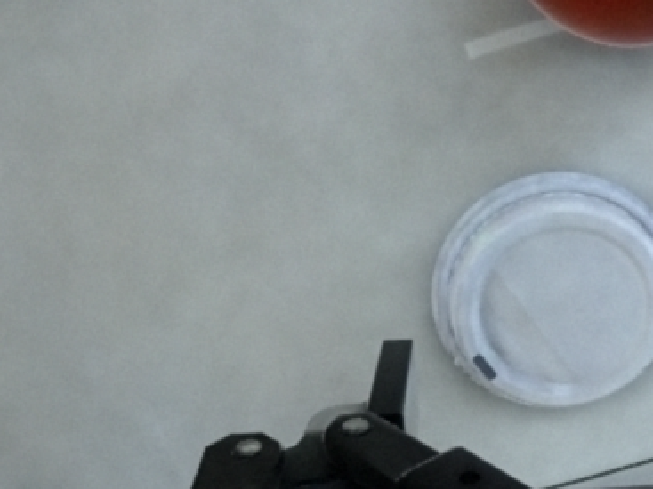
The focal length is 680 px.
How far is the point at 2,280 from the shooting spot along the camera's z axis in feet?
0.932

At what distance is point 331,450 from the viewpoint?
4.33 inches

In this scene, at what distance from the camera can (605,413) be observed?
0.244 m

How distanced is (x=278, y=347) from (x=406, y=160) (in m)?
0.089

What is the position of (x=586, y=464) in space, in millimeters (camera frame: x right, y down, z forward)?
(105, 90, 252)

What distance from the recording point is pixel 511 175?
0.227m

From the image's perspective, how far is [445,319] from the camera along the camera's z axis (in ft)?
0.787

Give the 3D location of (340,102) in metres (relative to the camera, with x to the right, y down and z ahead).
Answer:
(0.004, -0.049, 0.233)

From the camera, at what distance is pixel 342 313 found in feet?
0.836

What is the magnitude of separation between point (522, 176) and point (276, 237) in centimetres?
9.1

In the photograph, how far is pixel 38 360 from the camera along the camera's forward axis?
0.292 metres

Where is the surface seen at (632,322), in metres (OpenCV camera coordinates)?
(0.105, 0.026, 0.215)

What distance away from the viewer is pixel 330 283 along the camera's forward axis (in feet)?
0.828

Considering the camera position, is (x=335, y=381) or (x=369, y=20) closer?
(x=369, y=20)

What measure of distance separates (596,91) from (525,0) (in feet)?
0.129

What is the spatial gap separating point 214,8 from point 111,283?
0.382 ft

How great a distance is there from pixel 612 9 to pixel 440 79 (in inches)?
3.07

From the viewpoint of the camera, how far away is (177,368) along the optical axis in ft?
0.909

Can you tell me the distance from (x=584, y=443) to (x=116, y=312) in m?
0.201
